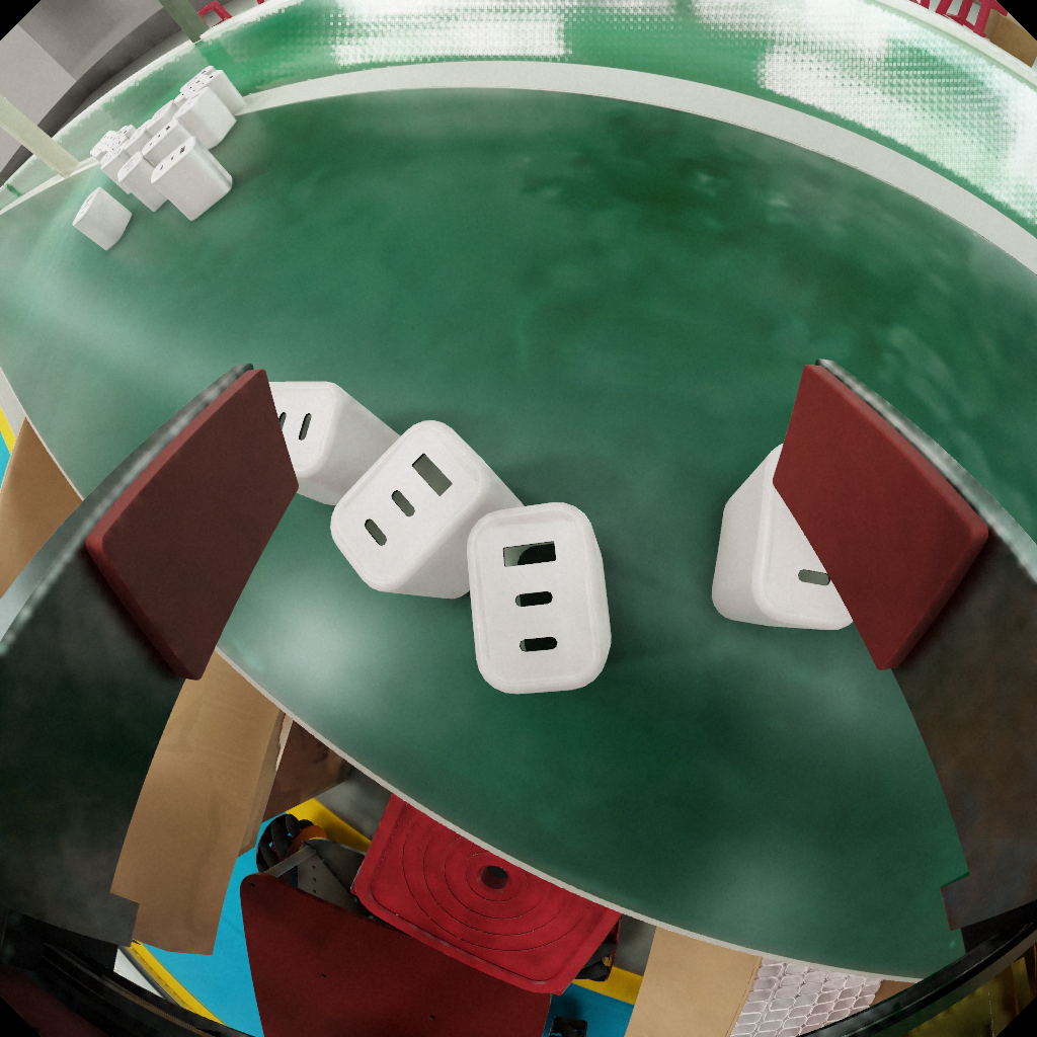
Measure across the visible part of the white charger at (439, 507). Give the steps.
True size ≈ 4.2 cm
Opposite edges: (365, 582), (485, 462)
Size in the image = sqrt((485 - 365)^2 + (582 - 462)^2) = 170 px
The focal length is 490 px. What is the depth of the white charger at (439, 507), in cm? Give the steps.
Depth = focal length * true size / size in the image = 490 * 4.2 / 170 = 12.1 cm
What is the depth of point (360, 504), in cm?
12.1
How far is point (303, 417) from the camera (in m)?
0.131
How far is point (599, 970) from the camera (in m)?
0.562
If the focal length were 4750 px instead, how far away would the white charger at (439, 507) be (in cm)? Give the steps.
Depth = focal length * true size / size in the image = 4750 * 4.2 / 170 = 117.4 cm
